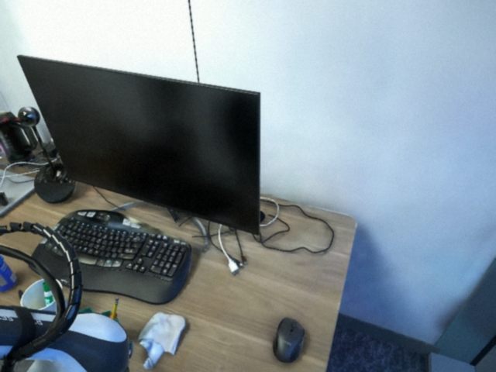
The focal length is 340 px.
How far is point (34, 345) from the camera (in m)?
0.342
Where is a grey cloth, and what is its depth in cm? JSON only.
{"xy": [163, 340], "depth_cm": 81.2}
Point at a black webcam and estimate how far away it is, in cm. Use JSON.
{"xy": [50, 184], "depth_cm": 121.3}
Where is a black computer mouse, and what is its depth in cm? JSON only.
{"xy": [285, 345], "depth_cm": 77.2}
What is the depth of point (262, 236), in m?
1.075
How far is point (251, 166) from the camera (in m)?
0.813
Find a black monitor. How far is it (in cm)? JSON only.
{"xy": [95, 125], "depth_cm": 95.7}
